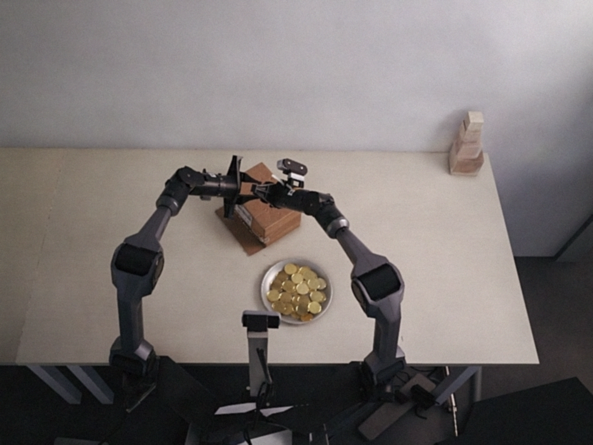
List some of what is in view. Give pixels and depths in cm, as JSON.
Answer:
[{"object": "silver metal plate", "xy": [320, 271], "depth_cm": 172.6}, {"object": "brown block", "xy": [464, 149], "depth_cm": 182.1}]

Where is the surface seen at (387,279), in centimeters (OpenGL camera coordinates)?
(18.7, -11.8, -124.2)

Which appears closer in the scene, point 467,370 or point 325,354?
point 325,354

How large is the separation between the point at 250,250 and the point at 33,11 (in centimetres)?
83.2

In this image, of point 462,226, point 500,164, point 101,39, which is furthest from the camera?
point 500,164

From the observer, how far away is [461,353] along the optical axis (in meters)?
1.635

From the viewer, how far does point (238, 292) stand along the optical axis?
169.5 cm

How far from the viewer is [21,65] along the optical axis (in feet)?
5.267

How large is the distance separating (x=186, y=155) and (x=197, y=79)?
32.5cm

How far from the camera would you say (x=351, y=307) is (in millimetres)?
1688

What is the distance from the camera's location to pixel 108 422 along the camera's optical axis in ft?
7.284

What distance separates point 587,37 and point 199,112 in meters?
1.079

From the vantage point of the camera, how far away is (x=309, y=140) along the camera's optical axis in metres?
1.911

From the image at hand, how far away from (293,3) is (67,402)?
167.2cm

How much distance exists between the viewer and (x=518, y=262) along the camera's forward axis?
263.9cm

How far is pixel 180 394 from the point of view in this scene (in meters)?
1.523

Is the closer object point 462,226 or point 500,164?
point 462,226

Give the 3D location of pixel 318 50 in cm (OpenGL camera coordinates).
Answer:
(5.9, 45.3, -158.2)
